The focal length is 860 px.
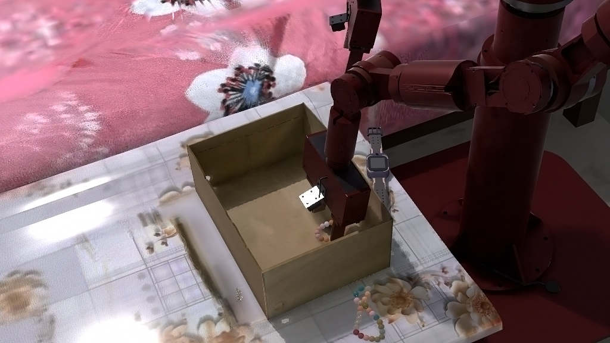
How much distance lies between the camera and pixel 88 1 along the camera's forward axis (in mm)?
1986

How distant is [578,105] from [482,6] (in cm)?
57.9

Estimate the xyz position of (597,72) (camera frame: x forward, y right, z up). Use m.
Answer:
(1.035, 0.353, 0.119)

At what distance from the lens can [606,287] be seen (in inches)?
65.66

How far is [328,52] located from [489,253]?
20.59 inches

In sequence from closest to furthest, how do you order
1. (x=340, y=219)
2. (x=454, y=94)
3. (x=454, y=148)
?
1. (x=454, y=94)
2. (x=340, y=219)
3. (x=454, y=148)

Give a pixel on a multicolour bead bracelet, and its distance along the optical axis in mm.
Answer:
(355, 327), 1326 mm

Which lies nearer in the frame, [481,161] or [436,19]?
[481,161]

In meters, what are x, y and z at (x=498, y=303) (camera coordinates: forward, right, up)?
(1.651, 0.373, -0.256)

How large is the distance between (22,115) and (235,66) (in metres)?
0.42

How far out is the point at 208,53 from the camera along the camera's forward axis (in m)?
1.77

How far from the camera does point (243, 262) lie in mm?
1369

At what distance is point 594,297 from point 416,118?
0.56m

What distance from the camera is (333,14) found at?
1.86 m

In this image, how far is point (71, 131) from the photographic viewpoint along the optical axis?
161.8 centimetres

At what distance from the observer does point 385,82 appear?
1208 millimetres

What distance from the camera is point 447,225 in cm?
178.1

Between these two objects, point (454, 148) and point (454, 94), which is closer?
point (454, 94)
